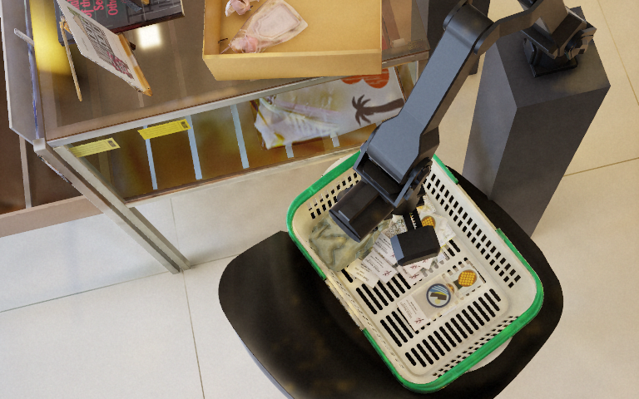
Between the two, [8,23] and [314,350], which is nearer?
[8,23]

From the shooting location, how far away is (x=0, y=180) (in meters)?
1.559

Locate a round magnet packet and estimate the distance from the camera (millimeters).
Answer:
(422, 300), 1489 millimeters

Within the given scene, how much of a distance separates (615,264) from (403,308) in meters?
0.690

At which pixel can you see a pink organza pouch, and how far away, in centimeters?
(250, 36), 124.2 centimeters

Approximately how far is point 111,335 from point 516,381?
96.5cm

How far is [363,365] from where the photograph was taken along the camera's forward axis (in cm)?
143.3

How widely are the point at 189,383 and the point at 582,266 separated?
0.968m

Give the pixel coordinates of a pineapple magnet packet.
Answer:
[465,286]

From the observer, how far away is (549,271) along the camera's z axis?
152.0 centimetres

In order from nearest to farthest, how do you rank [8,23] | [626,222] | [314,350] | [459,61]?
[459,61], [8,23], [314,350], [626,222]

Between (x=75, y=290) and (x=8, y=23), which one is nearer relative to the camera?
(x=8, y=23)

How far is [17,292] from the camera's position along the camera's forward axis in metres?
2.045

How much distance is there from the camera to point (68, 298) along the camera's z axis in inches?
79.78

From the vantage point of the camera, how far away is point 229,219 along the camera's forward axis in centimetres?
205.0

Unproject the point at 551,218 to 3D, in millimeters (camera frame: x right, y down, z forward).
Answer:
(559, 45, 1969)

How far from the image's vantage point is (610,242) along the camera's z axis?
1.936 m

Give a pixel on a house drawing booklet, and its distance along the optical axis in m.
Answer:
[96,36], 1.174 m

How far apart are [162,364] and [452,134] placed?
2.993 feet

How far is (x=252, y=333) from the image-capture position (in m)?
1.246

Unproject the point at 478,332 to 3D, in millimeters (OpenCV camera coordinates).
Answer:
(289, 240, 1478)
